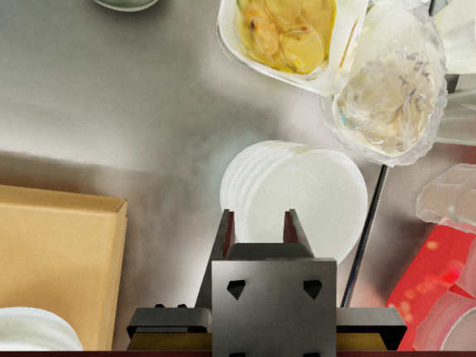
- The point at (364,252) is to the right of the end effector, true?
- yes
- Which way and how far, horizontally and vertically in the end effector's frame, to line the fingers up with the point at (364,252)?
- right: 18.0 centimetres; down: 17.5 centimetres
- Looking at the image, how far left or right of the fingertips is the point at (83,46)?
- left: 15.9 centimetres
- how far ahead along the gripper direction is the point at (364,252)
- roughly 15.7 centimetres
